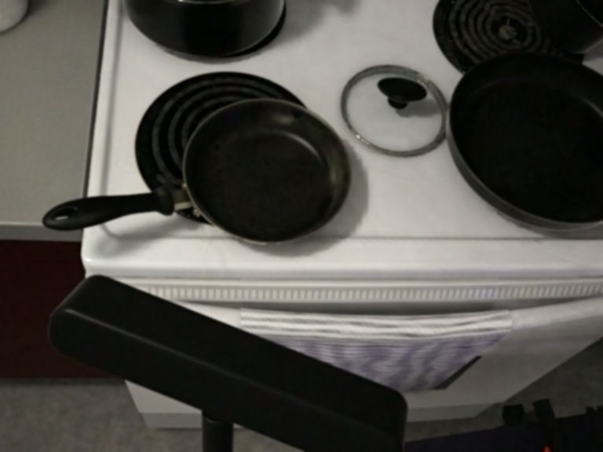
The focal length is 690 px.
Guess how far the large black frying pan located at (524, 147) is from the lens.
1) 158.8 centimeters
2) 90.0 centimeters
2
From the large black frying pan located at (524, 147), how far is the glass lid located at (393, 112)?
1) 9.8 centimeters
2) 31.8 centimeters
3) 17.7 centimeters
3
Camera distance of pixel (173, 53)?
1) 93.3 centimeters
2) 165.2 centimeters
3) 292.5 centimeters
1
Is it the glass lid located at (393, 112) or pixel (112, 397) that's farther from the camera?
1) the glass lid located at (393, 112)
2) pixel (112, 397)
2
